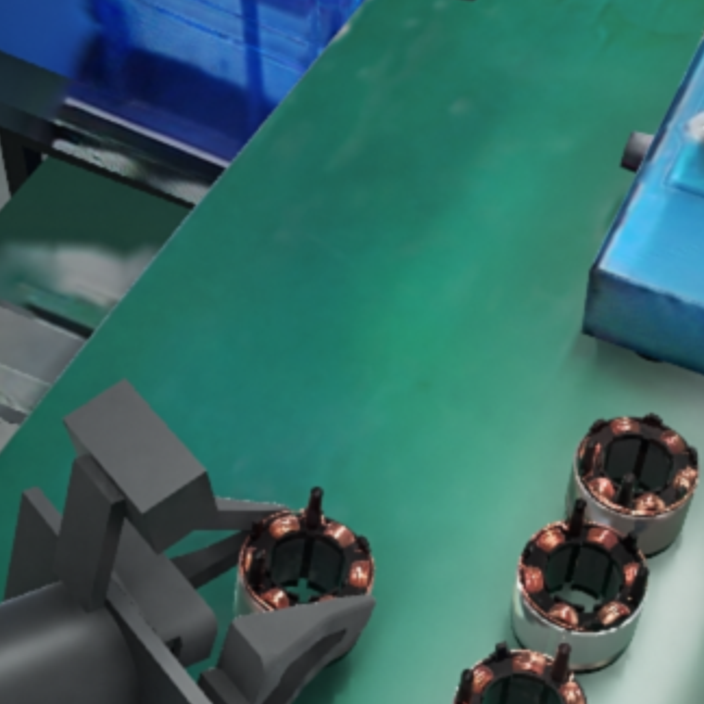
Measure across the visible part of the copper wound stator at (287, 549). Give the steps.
Real size: about 4.6 cm
Edge pixels: (239, 559), (363, 536)
Size in pixels = sqrt((363 - 239)^2 + (559 - 536)^2) = 126 px
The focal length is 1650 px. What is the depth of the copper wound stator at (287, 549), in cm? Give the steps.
Depth = focal length * real size / size in pixels = 1650 * 4.6 / 126 = 60.2 cm
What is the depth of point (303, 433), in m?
0.692
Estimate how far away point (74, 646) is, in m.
0.508
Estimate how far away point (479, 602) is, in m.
0.646
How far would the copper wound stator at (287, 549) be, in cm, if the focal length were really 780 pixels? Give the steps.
Depth = focal length * real size / size in pixels = 780 * 4.6 / 126 = 28.5 cm
